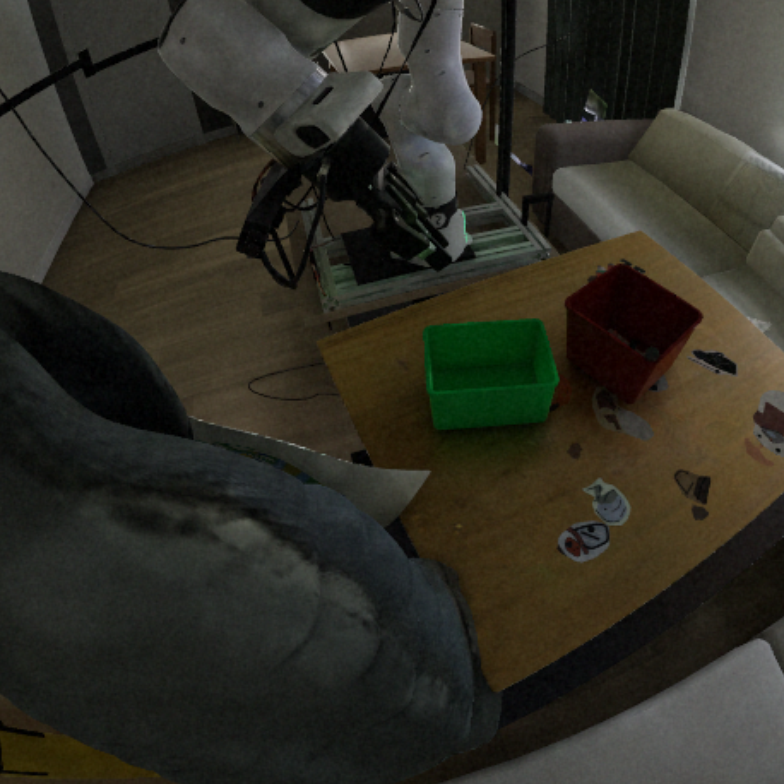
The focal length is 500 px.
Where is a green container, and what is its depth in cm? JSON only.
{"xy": [502, 353], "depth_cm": 61.9}
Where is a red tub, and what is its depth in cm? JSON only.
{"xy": [611, 293], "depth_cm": 63.4}
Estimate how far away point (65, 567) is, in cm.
13.9
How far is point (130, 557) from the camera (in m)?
0.156
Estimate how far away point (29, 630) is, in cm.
12.8
